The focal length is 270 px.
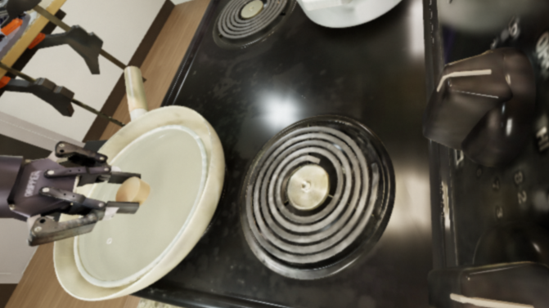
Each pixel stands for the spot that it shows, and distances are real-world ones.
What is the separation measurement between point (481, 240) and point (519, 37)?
7.9 centimetres

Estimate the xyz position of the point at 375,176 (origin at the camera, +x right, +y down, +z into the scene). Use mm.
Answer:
(130, 27, 322)

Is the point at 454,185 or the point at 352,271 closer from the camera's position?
the point at 454,185

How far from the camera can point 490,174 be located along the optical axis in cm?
10.3

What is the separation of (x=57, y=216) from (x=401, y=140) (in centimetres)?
191.2

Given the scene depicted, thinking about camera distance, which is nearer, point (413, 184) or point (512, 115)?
point (512, 115)

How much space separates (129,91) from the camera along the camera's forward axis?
578mm

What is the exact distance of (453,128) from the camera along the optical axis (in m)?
0.104

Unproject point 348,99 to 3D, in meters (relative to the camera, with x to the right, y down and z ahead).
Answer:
(0.118, -0.087, 0.400)

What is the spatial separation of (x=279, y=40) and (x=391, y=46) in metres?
0.237

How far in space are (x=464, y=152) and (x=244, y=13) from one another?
634 millimetres

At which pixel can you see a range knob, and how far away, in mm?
(472, 105), 87 mm

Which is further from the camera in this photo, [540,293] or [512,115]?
[512,115]

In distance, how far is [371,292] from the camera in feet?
0.939

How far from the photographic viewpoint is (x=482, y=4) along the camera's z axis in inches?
4.59

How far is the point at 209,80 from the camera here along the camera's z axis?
23.65 inches

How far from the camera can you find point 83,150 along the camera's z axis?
17.86 inches

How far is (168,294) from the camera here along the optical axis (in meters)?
0.417
